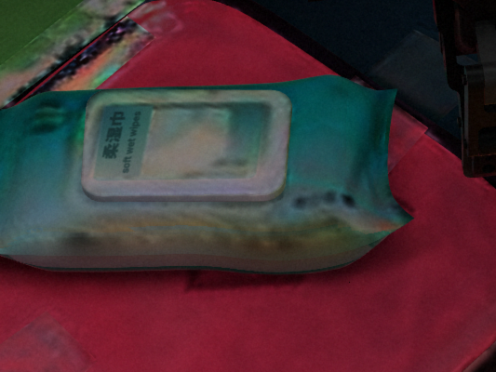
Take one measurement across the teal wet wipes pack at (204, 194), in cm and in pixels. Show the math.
True size ≈ 9.4 cm
Endpoints: (197, 85), (209, 270)
Size in pixels = √((209 − 197)² + (270 − 85)²) = 185 px
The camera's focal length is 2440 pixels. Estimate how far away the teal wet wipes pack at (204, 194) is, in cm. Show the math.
Distance = focal length × true size / size in pixels = 2440 × 9.4 / 185 = 124.0 cm
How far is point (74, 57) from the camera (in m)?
1.298
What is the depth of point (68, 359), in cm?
118.0
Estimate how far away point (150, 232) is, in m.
1.181
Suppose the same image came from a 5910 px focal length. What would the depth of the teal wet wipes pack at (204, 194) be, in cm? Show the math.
Distance = focal length × true size / size in pixels = 5910 × 9.4 / 185 = 300.3 cm
